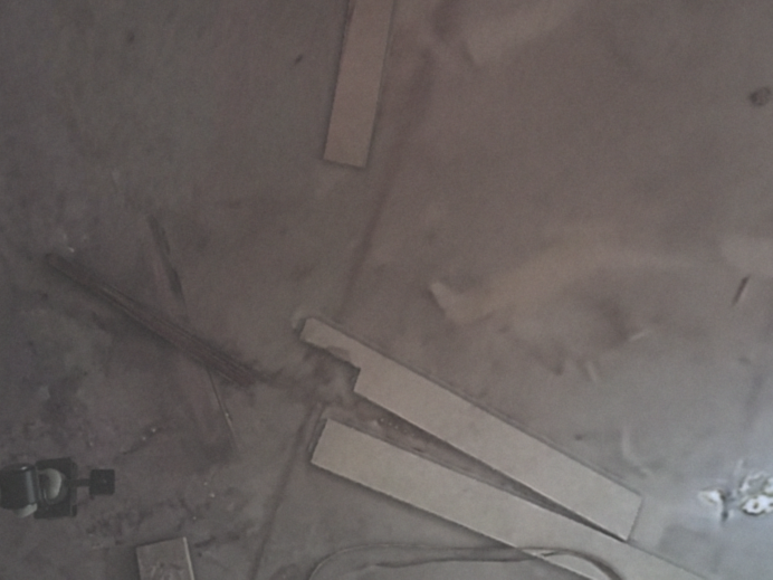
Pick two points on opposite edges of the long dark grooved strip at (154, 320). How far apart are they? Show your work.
True size ≈ 47.2 cm
Endpoints: (51, 252), (251, 384)
Apparent size = √((251 - 51)² + (384 - 252)²) = 240 px
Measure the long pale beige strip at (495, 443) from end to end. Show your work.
True size ≈ 77.1 cm
Endpoints: (300, 335), (634, 520)
Apparent size = √((634 - 300)² + (520 - 335)²) = 382 px
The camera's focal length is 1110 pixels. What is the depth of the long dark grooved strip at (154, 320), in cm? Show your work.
Distance = focal length × true size / apparent size = 1110 × 47.2 / 240 = 218.3 cm
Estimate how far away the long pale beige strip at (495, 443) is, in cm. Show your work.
Distance = focal length × true size / apparent size = 1110 × 77.1 / 382 = 224.0 cm
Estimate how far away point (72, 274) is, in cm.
220.0
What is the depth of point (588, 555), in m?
2.214
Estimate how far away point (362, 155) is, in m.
2.363
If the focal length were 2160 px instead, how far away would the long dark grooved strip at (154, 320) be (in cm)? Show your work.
Distance = focal length × true size / apparent size = 2160 × 47.2 / 240 = 424.8 cm
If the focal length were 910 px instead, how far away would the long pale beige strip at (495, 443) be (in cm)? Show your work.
Distance = focal length × true size / apparent size = 910 × 77.1 / 382 = 183.7 cm
